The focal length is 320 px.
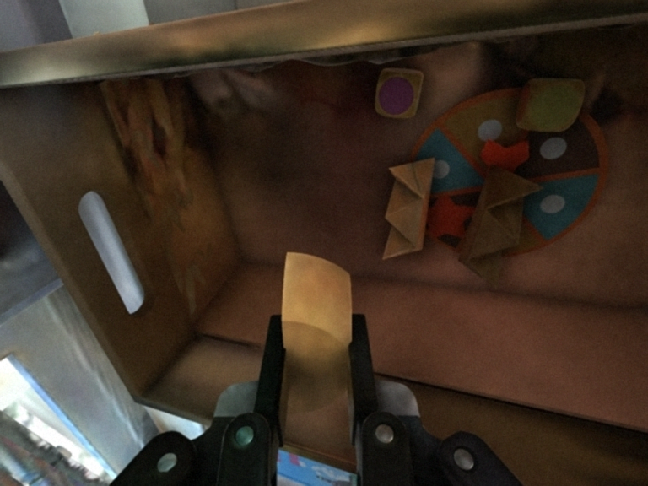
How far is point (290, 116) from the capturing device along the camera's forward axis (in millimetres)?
196

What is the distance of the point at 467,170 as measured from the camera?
178 mm

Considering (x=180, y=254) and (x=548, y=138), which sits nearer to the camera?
(x=548, y=138)

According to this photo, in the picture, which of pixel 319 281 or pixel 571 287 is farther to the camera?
pixel 571 287

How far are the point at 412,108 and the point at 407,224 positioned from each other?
0.062 m

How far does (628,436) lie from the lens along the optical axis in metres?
0.153

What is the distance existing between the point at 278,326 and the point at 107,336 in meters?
0.116

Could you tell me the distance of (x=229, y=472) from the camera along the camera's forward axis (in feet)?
0.247

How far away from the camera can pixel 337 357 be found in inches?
4.35

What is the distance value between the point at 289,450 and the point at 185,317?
0.113 metres

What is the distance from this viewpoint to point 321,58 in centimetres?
11.5

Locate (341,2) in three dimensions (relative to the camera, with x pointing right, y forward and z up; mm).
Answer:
(3, 64, 48)

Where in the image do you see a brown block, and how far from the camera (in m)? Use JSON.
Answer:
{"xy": [496, 216], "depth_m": 0.162}

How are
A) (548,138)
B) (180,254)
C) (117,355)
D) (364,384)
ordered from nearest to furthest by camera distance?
1. (364,384)
2. (548,138)
3. (117,355)
4. (180,254)

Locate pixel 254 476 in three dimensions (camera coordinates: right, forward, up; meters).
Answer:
(-0.016, 0.075, -0.054)

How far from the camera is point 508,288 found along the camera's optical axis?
0.212m

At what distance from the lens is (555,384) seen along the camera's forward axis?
168 mm

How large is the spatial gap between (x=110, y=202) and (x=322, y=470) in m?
0.325
